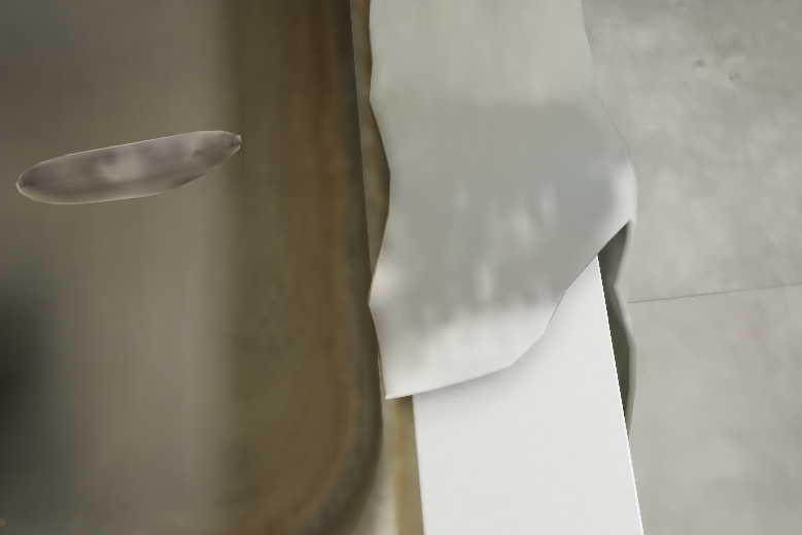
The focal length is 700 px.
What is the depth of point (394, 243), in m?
0.19
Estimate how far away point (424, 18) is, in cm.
21.3
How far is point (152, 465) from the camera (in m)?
0.38
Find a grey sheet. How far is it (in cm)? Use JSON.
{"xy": [451, 131], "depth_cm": 20.0}
